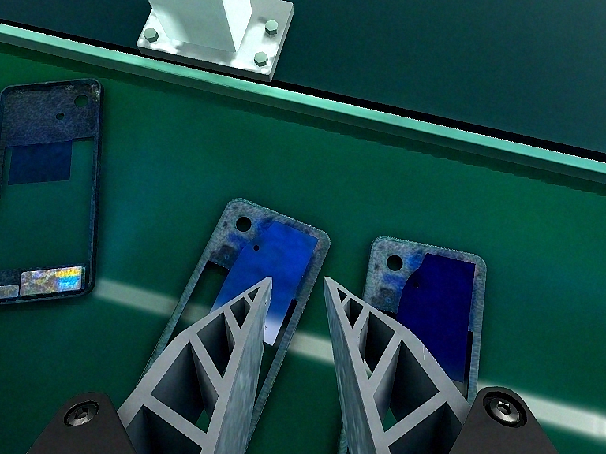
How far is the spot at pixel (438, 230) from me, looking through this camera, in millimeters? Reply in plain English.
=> The estimated depth of the spot at pixel (438, 230) from the camera is 233 mm.
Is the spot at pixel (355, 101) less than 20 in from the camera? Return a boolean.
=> True
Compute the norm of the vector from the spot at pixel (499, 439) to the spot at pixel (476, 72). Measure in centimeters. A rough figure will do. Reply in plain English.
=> The real-world distance between the spot at pixel (499, 439) and the spot at pixel (476, 72) is approximately 26 cm.
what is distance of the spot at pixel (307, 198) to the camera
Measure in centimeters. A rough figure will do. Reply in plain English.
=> In camera coordinates, the spot at pixel (307, 198) has a depth of 24 cm.
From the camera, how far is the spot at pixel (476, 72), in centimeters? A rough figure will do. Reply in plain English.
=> The distance from the camera to the spot at pixel (476, 72) is 25 cm.
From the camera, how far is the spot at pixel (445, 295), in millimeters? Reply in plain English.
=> The spot at pixel (445, 295) lies at roughly 215 mm from the camera.
